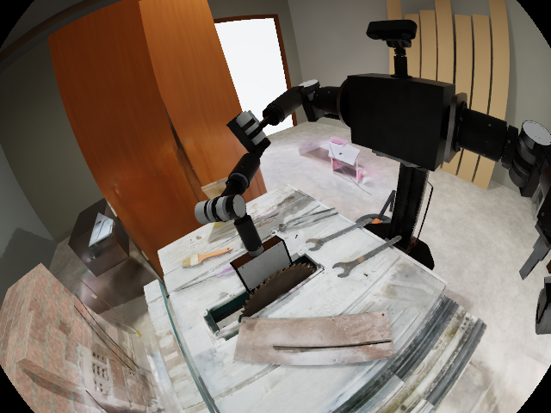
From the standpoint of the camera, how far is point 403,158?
1.959ft

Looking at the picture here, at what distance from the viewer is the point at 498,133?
31.4 centimetres

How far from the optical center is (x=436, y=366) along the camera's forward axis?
0.31 m

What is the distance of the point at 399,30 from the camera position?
380 millimetres

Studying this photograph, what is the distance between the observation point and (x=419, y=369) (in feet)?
1.05

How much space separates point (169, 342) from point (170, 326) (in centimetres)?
4.9

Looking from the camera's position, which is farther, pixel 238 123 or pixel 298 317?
pixel 238 123

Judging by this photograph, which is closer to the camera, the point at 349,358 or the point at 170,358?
the point at 349,358

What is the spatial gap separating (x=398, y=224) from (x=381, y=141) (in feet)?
2.07

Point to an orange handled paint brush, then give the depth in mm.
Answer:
(193, 261), 674 mm

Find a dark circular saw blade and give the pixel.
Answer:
(267, 295)

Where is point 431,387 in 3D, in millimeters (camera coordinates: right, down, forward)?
(347, 402, 275)

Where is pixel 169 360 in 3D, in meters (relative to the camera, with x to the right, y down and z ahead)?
(-0.272, 0.393, 0.417)

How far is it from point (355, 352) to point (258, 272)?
297mm

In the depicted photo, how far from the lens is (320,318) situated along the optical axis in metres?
0.46

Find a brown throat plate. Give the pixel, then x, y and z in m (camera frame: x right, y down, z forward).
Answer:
(364, 335), at (0.197, 0.287, 0.398)

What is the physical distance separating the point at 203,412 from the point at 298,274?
1.415 feet

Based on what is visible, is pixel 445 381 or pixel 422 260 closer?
pixel 445 381

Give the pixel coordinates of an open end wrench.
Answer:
(318, 241)

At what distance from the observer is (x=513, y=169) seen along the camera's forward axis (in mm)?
327

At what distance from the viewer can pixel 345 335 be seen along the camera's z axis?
0.41 metres
